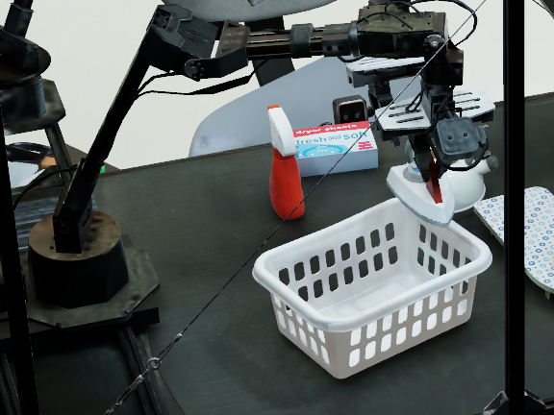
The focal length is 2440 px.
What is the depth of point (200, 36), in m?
3.068
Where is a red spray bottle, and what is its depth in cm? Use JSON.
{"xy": [285, 183], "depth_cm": 344.4}
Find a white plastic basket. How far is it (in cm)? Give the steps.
Position in the image: (386, 319)
Endpoints: (278, 327), (474, 236)
Size in pixels = √((474 − 278)² + (327 − 236)²) = 216 px
Actual size ≈ 28.9 cm
Distance from the camera = focal length × actual size ÷ size in pixels = 2440 × 28.9 ÷ 216 = 326.5 cm
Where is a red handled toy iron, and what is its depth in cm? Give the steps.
Position in the image: (439, 201)
Endpoints: (406, 207), (447, 176)
Size in pixels = √((447 − 406)² + (207 − 176)²) = 51 px
Actual size ≈ 6.9 cm
Distance from the camera = focal length × actual size ÷ size in pixels = 2440 × 6.9 ÷ 51 = 330.1 cm
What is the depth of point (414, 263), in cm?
333.6
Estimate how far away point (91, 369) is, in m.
3.199
